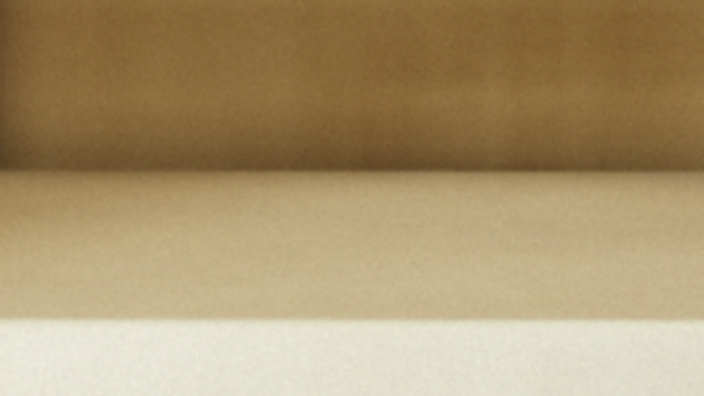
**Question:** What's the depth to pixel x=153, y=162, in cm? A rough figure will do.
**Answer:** I'd say 18 centimeters.

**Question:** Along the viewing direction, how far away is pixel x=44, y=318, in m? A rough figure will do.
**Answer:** Roughly 0.10 meters.

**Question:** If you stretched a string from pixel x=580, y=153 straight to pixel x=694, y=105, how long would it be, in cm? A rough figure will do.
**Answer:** 1 centimeter or so.

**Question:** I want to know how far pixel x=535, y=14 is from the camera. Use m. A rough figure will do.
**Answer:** Depth: 0.18 meters.

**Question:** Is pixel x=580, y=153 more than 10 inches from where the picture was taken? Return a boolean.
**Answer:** false

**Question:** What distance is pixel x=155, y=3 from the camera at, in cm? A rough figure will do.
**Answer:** Roughly 18 centimeters.

